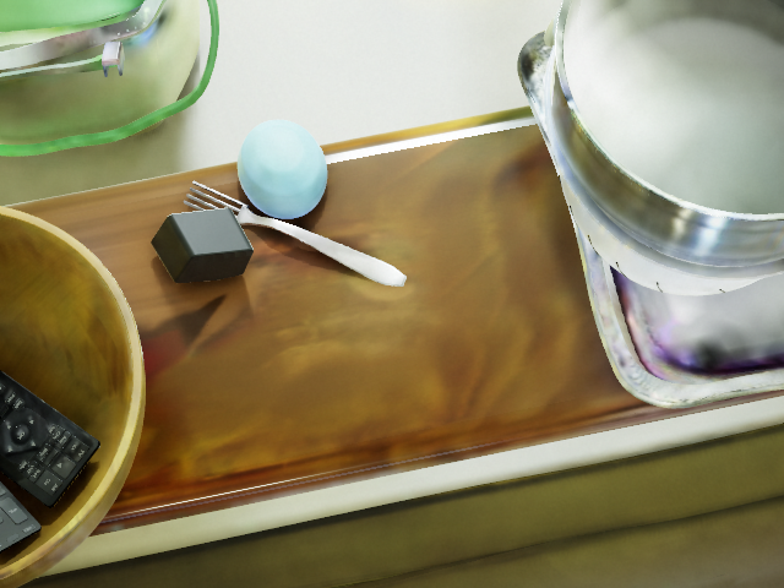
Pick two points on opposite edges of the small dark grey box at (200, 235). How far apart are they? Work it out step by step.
Actual span ≈ 5.6 cm
Edge pixels: (198, 210), (205, 281)
Span in the image = √((205 − 198)² + (281 − 210)²) = 71 px
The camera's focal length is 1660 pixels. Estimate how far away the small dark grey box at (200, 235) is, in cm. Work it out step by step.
Depth = focal length × actual span / span in the image = 1660 × 5.6 / 71 = 130.9 cm
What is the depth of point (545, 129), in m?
1.239
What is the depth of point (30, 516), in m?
1.152
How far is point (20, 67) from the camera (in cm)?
133.0
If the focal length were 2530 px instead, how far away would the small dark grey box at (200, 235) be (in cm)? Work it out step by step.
Depth = focal length × actual span / span in the image = 2530 × 5.6 / 71 = 199.5 cm
